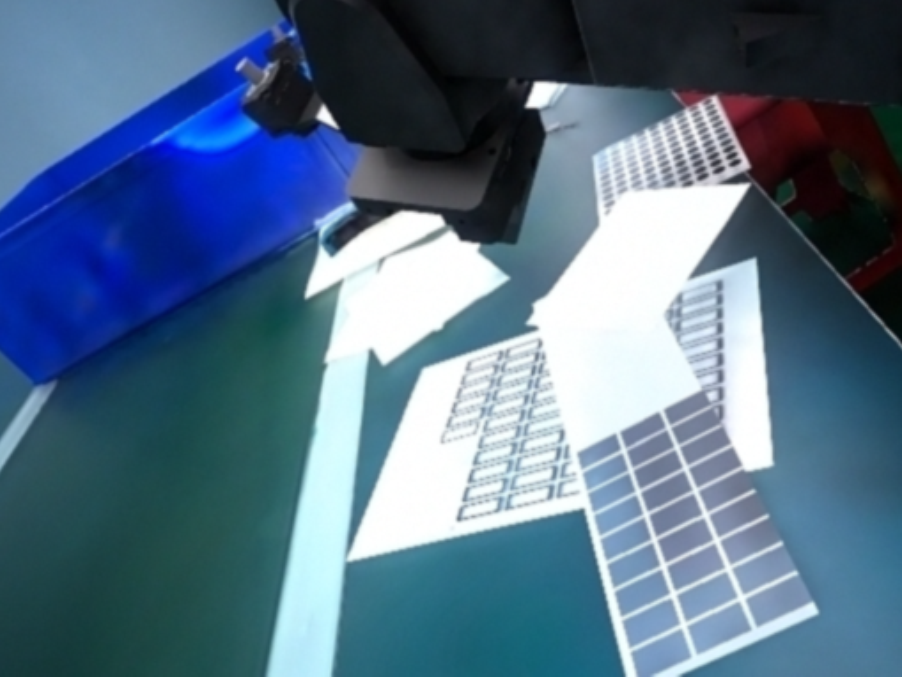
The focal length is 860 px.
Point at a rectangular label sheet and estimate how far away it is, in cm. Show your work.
Pixel: (693, 507)
Opposite edges: (585, 507), (742, 467)
Apparent size = sqrt((742 - 585)^2 + (507 - 467)^2) = 162 px
Physical size: about 8.1 cm
Depth = focal length * physical size / apparent size = 860 * 8.1 / 162 = 43.0 cm
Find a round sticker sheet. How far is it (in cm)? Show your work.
Pixel: (661, 146)
Opposite edges: (597, 193), (733, 131)
Apparent size = sqrt((733 - 597)^2 + (193 - 131)^2) = 149 px
Physical size: about 11.5 cm
Depth = focal length * physical size / apparent size = 860 * 11.5 / 149 = 66.4 cm
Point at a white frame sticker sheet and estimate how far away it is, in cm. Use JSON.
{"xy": [520, 440], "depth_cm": 49.8}
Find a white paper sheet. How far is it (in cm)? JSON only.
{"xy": [638, 261], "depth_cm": 58.0}
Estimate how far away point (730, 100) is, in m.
1.441
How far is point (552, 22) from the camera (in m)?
0.285
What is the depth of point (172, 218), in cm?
96.4
